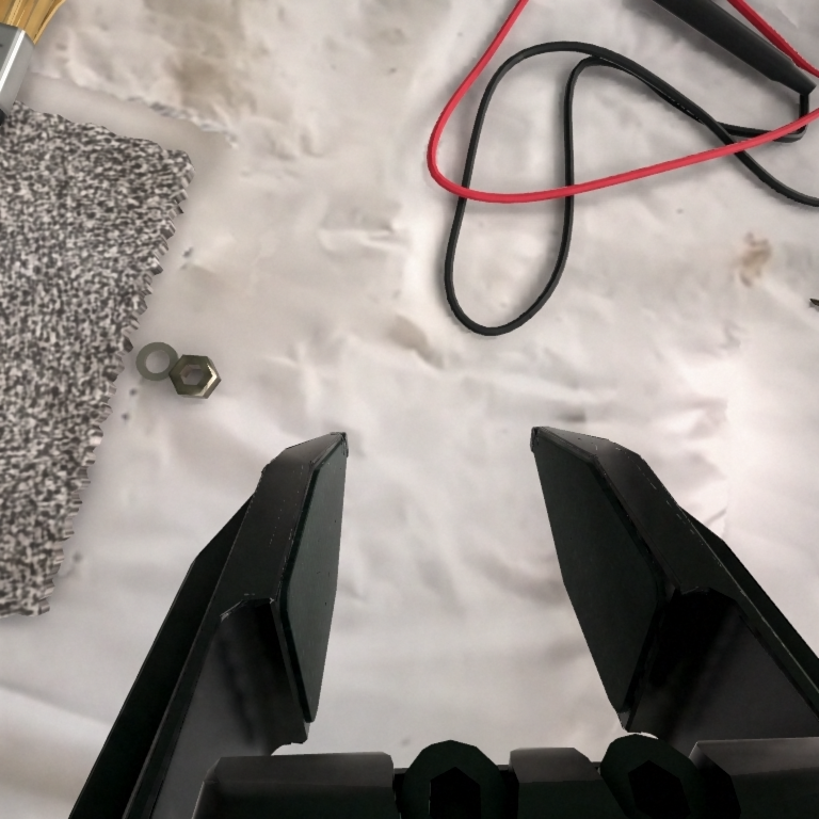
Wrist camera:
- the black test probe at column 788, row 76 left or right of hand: Right.
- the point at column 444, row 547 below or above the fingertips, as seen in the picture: Below.
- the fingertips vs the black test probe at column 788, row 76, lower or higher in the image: Lower.
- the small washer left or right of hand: Left.
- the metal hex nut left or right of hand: Left.
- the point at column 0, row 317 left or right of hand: Left.
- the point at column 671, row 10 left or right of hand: Right.
